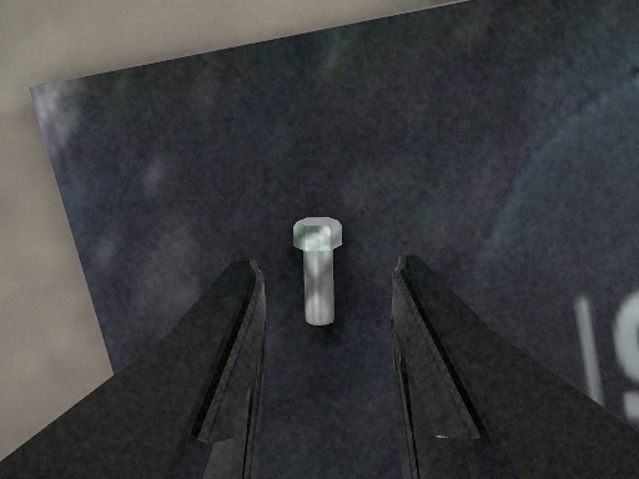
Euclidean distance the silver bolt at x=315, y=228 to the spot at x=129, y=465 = 0.076 metres
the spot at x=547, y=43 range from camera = 0.138 metres
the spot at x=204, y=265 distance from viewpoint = 0.145 metres
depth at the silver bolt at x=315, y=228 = 0.135 metres
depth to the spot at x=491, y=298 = 0.147 metres
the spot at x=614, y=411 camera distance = 0.152 metres
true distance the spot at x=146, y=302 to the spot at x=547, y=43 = 0.098 metres
